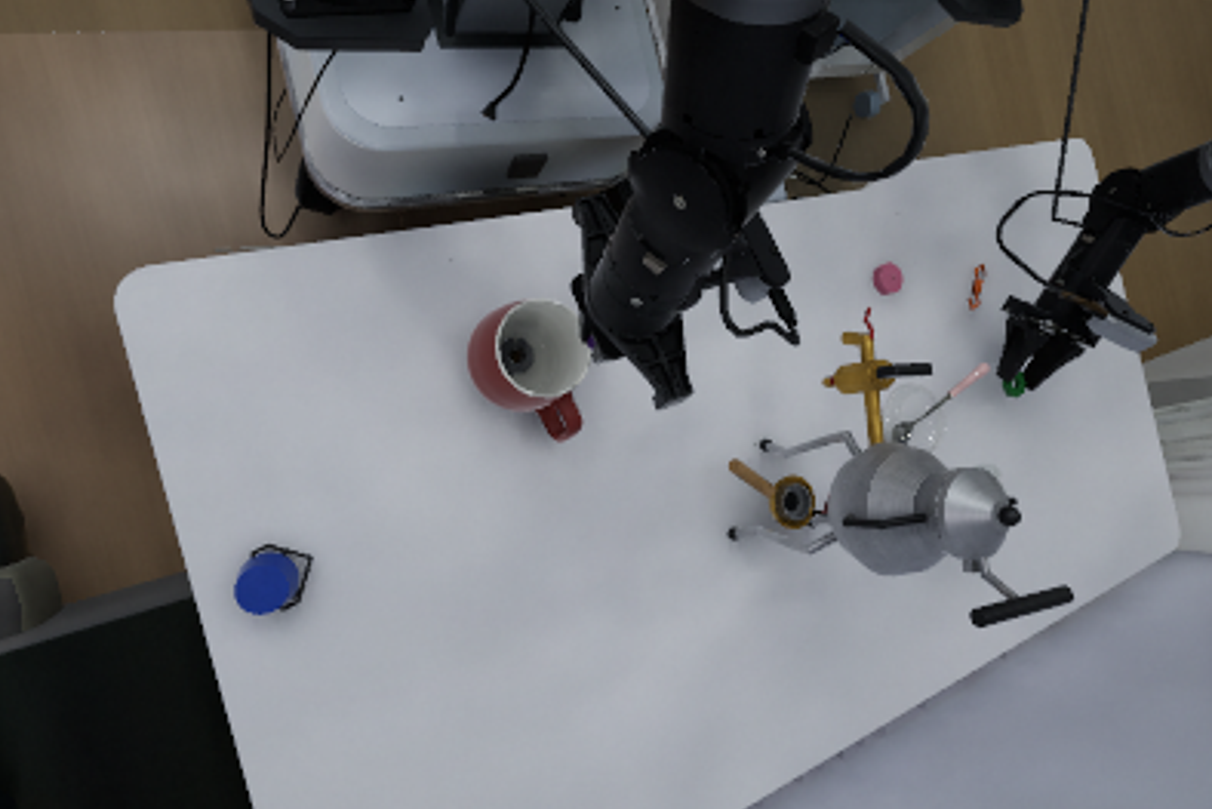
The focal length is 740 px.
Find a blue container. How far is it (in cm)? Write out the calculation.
Position in the image: (263, 589)
Edges: (261, 615), (280, 547)
Size in the image = sqrt((280 - 261)^2 + (615 - 547)^2) = 71 px
True size: about 5.1 cm
Distance from the camera = focal length * true size / size in the image = 740 * 5.1 / 71 = 53.2 cm
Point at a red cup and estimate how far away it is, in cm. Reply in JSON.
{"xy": [546, 342], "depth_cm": 67.9}
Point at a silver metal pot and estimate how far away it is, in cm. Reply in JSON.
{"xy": [905, 515], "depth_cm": 56.4}
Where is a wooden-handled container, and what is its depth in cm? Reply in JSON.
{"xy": [742, 469], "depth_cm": 69.6}
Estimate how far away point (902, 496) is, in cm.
56.8
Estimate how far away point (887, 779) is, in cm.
74.8
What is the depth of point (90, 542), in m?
1.131
